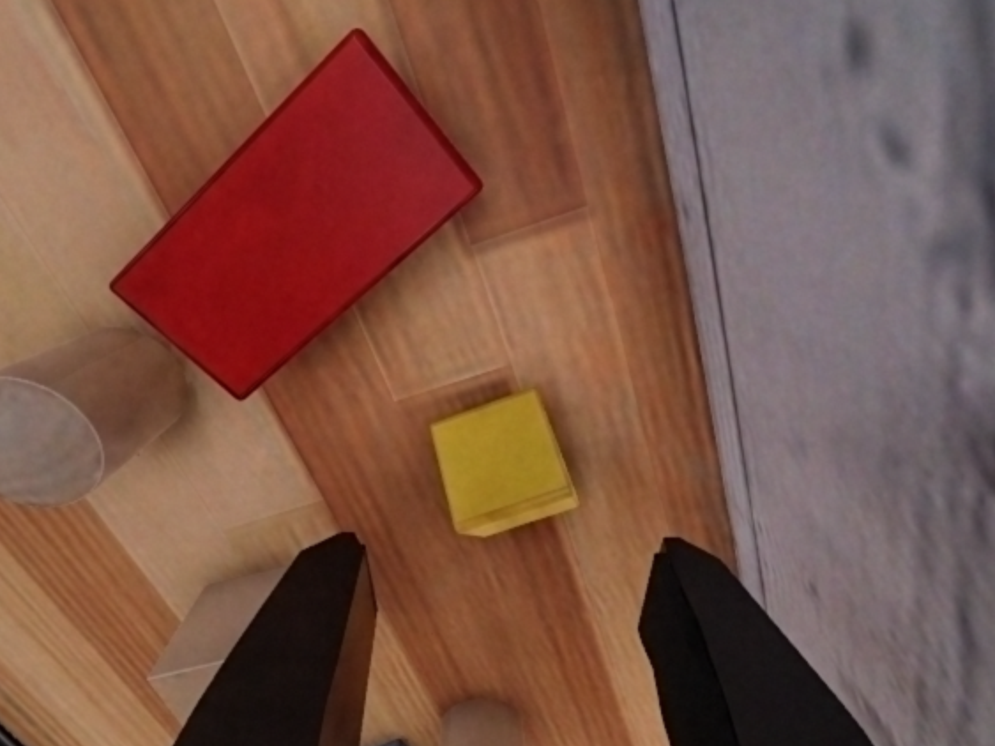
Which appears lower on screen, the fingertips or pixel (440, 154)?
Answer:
the fingertips
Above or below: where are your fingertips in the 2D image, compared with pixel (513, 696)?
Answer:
above
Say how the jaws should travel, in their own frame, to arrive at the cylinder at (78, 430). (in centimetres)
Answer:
8.1 centimeters to the left, then 2.7 centimeters up, then 1.1 centimeters forward
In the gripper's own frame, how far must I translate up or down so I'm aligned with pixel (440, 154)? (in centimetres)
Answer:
7.4 centimeters up
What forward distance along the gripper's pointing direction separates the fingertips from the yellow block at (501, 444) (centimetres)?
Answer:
approximately 3.2 centimeters
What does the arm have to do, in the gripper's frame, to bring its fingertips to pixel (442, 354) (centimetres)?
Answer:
1.5 centimeters to the left, then 2.6 centimeters up, then 4.3 centimeters forward
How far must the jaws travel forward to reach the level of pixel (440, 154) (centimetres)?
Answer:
approximately 2.0 centimeters
